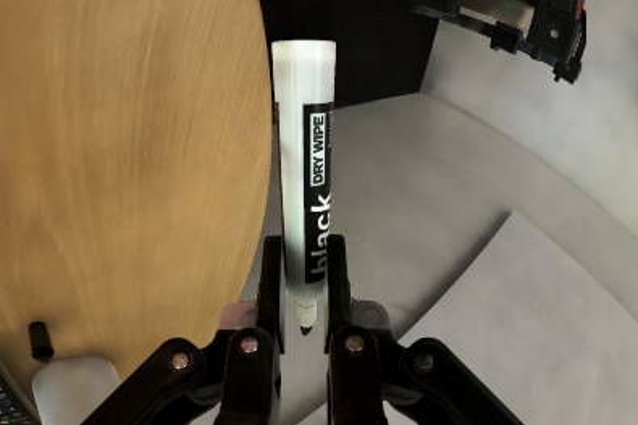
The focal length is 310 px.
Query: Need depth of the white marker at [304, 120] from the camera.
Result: 8.4 cm.
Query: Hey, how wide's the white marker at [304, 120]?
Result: 1.6 cm.
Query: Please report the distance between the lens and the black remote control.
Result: 15.2 cm.
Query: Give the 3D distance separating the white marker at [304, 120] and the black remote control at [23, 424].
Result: 34.3 cm.
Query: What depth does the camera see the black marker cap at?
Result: 13.9 cm.
